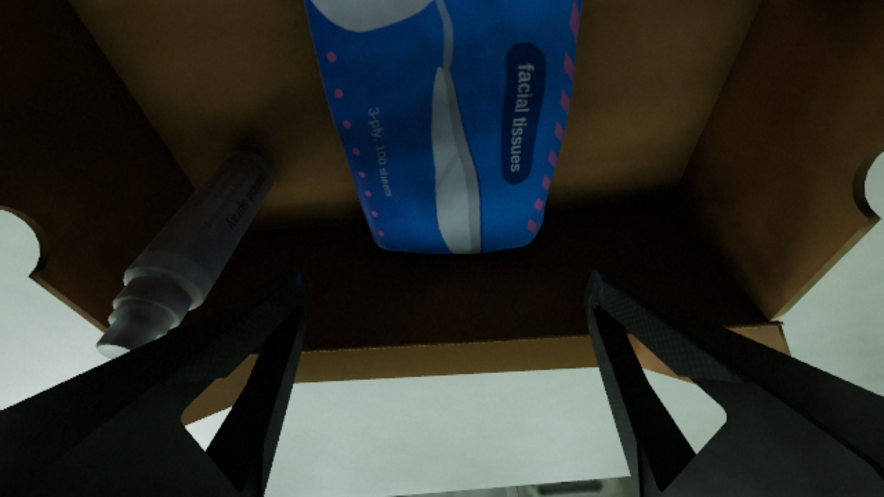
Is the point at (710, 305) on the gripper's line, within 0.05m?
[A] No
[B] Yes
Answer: [A]
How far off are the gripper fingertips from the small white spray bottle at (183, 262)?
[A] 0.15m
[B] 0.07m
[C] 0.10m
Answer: [C]
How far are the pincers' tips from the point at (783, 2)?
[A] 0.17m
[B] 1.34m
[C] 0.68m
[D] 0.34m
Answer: [A]
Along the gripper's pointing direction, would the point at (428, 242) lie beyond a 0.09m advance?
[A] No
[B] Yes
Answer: [A]
